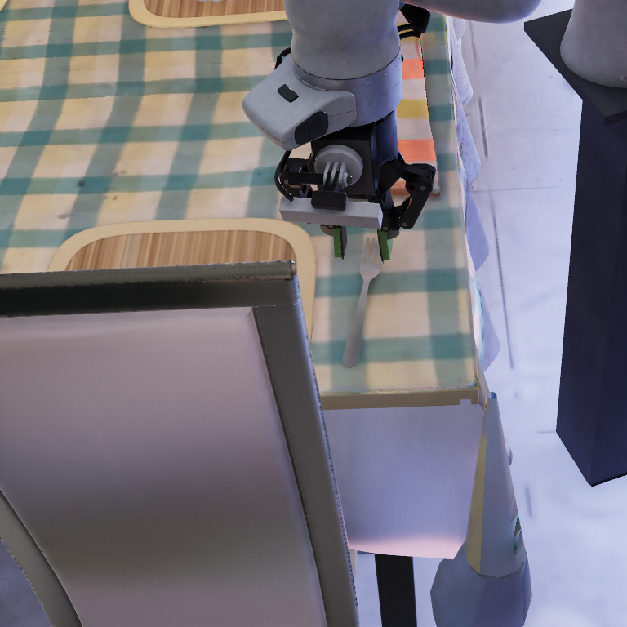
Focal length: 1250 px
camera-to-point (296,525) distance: 1149 millimetres
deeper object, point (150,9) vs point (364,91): Point (150,9)
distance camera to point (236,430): 998 millimetres
